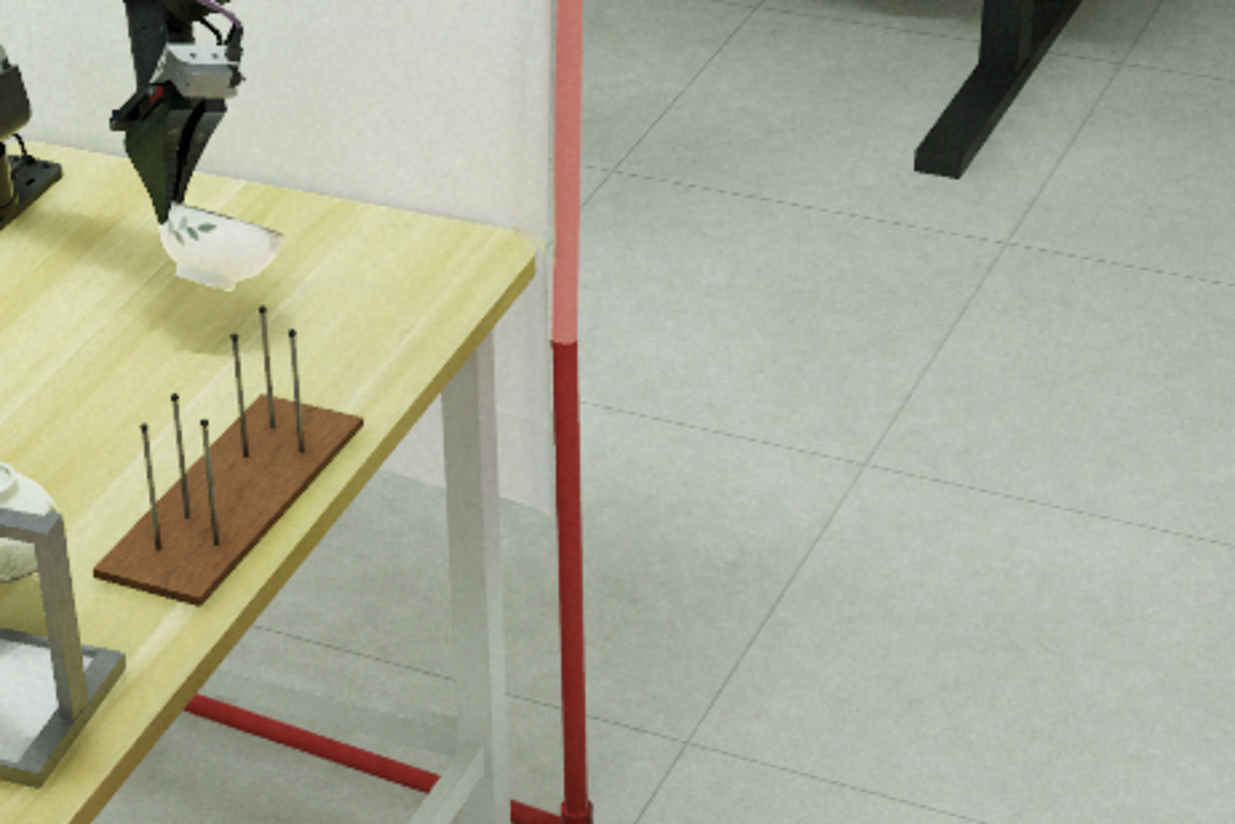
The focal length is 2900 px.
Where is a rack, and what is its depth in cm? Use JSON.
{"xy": [292, 442], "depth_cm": 244.1}
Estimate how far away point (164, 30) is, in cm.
250.4
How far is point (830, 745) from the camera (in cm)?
323.0
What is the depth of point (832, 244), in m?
4.125
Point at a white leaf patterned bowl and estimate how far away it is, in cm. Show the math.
Location: (207, 252)
Endpoints: (160, 234), (266, 264)
Span in the image = √((266 - 160)² + (264 - 234)²) = 110 px
Real span ≈ 9.7 cm
Distance from the camera = focal length × real span / span in the image = 2900 × 9.7 / 110 = 255.7 cm
